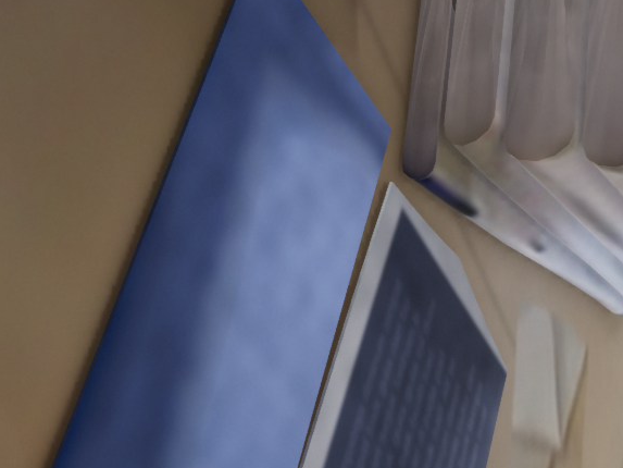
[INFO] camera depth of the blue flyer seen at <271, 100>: 22.7 cm
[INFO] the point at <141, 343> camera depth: 19.4 cm
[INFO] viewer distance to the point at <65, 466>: 17.9 cm
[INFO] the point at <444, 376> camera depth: 29.0 cm
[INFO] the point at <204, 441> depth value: 20.8 cm
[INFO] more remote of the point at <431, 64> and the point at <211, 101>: the point at <431, 64>
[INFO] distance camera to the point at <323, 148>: 24.3 cm
